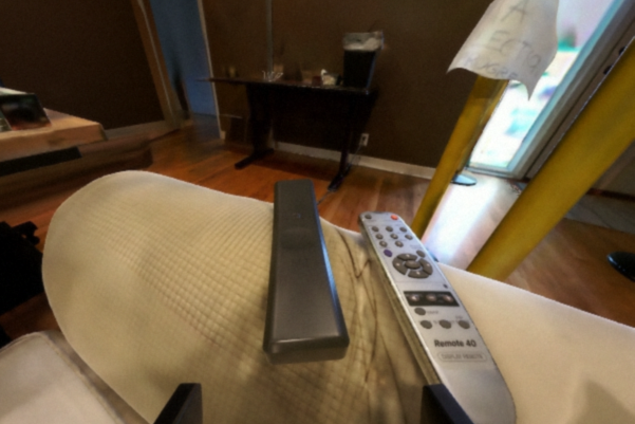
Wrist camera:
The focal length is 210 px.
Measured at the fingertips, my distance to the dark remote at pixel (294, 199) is sixteen centimetres.
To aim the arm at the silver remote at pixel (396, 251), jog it eight centimetres to the right and two centimetres up.
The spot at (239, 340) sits ten centimetres from the gripper's fingertips.
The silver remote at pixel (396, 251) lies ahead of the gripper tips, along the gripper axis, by nine centimetres.
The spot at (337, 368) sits eight centimetres from the gripper's fingertips.
